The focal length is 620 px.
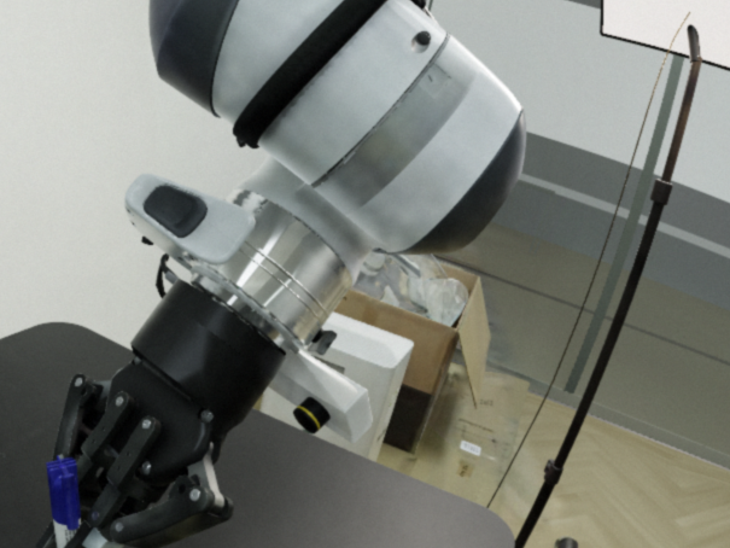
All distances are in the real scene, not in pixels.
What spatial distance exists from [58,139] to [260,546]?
3.287 feet

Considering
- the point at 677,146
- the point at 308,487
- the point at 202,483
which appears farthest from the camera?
the point at 677,146

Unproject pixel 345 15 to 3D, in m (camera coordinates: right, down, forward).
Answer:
(-0.006, -0.098, 0.220)

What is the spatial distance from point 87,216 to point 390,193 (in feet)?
4.158

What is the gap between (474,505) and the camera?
669 mm

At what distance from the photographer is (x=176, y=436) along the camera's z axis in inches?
11.56

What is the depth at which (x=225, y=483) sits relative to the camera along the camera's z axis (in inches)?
23.54

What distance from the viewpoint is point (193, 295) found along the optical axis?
302 millimetres

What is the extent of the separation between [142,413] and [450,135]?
8.29 inches

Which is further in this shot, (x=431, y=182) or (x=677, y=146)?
(x=677, y=146)

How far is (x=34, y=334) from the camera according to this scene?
0.763 m

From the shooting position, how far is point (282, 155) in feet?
0.849

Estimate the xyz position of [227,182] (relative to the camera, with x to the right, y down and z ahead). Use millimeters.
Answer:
(-418, -280, 1840)

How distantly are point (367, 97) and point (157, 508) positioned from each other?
0.697 ft

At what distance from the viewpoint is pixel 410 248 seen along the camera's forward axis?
0.273 m

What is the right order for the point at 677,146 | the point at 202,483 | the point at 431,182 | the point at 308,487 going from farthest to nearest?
the point at 677,146 → the point at 308,487 → the point at 202,483 → the point at 431,182

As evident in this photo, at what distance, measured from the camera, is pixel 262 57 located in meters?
0.225

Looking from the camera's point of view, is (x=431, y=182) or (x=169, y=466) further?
(x=169, y=466)

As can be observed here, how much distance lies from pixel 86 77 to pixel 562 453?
3.930 ft

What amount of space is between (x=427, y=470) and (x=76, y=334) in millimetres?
1464

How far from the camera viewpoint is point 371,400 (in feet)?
5.221

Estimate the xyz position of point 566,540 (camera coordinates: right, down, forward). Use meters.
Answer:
(0.248, 0.317, 0.673)
